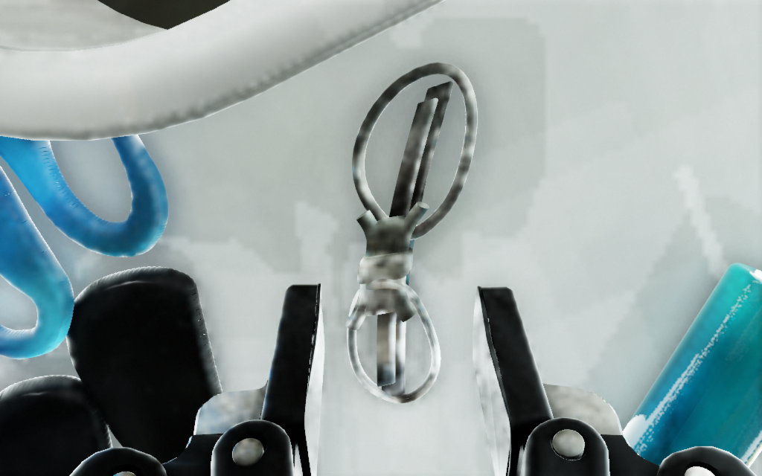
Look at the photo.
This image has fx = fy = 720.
Comparing distances from the fingertips to the blue scissors near (90, 235) and to the surface at (464, 339), the shorter one belongs to the surface at (464, 339).
Lining my fingers up with the surface at (582, 349) takes a sideways move of 1.8 inches to the right.
The gap from the gripper tips to the surface at (714, 122) is around 3.3 inches.
The z-distance from the camera to the surface at (582, 349) is 7.0 inches.
